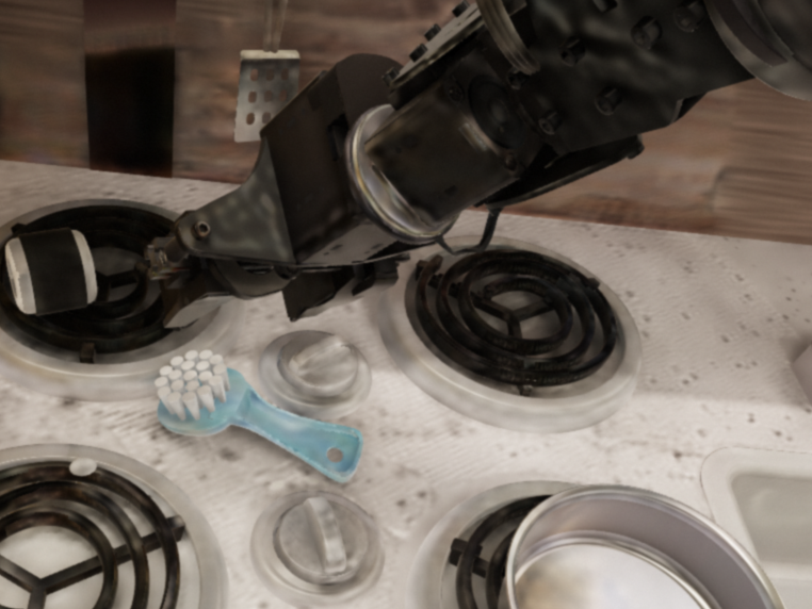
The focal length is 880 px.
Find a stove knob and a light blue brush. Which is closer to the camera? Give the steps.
Stove knob: pixel (307, 546), depth ≈ 33.4 cm
Light blue brush: pixel (184, 406), depth ≈ 37.2 cm
Comparison: 33.4 < 37.2
Closer: stove knob
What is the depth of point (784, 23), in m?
0.12
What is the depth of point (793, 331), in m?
0.48
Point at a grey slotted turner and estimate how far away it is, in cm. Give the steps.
Location: (249, 59)
Opposite edges: (241, 66), (299, 70)
Apparent span = √((299 - 241)² + (70 - 66)²) = 58 px
True span ≈ 2.7 cm
Depth = focal length × true span / apparent span = 880 × 2.7 / 58 = 41.0 cm
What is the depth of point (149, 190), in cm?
49.2
